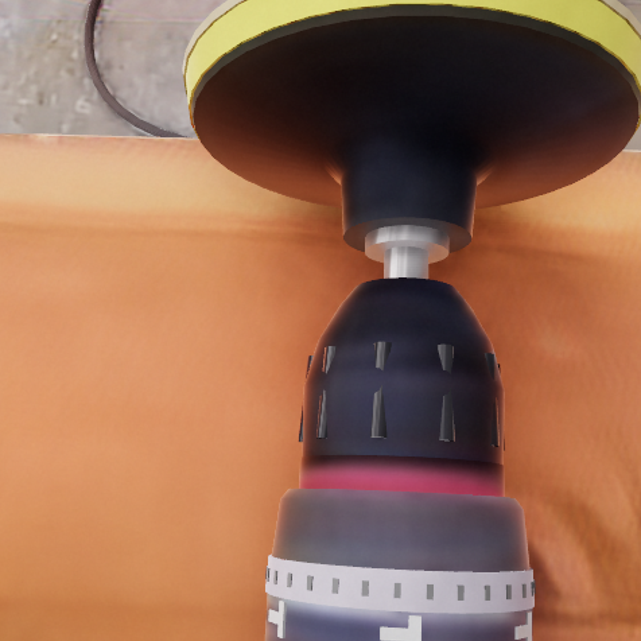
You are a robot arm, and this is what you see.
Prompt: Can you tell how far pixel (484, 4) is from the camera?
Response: 13.3 cm

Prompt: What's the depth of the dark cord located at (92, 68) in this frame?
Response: 108.0 cm

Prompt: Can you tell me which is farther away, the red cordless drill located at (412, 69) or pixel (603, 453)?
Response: pixel (603, 453)

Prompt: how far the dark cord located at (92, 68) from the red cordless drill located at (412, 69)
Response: 102.3 cm

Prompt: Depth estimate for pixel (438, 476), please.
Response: 14.3 cm

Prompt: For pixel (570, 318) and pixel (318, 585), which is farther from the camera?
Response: pixel (570, 318)

